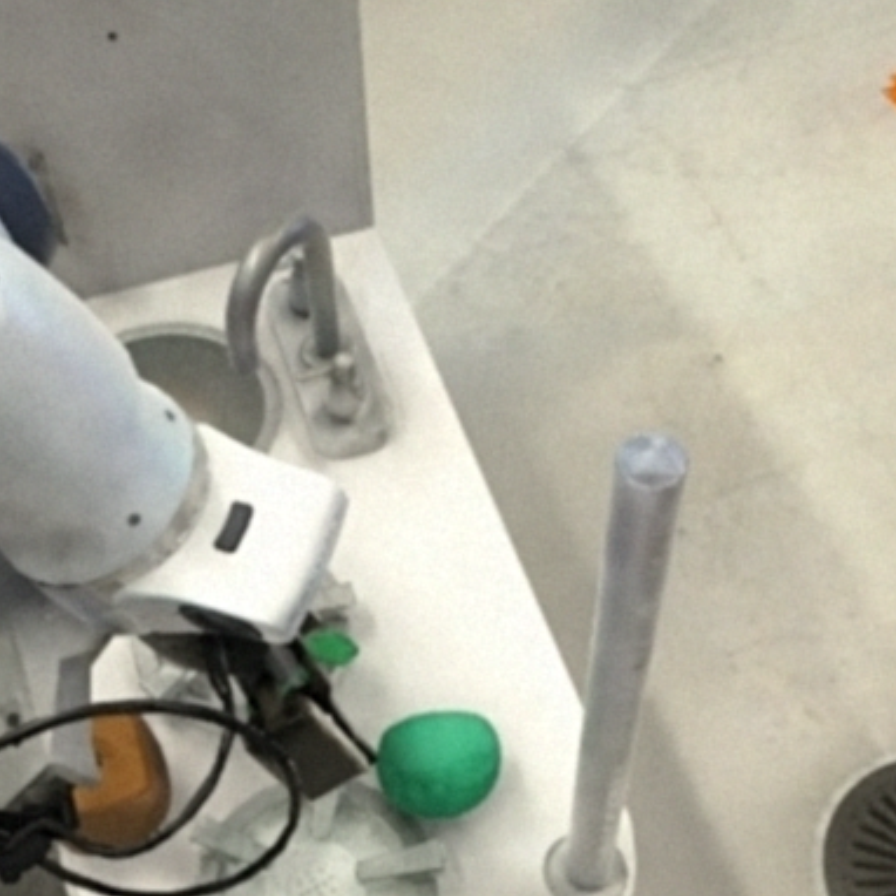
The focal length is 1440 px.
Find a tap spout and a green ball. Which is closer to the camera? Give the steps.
Tap spout: at (322, 275), depth ≈ 90.9 cm
Green ball: at (463, 761), depth ≈ 75.9 cm
Compare the depths: 75.9 < 90.9
Closer to the camera: green ball
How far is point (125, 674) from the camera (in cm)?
86.6
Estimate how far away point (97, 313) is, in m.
1.04
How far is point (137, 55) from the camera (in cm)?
90.0
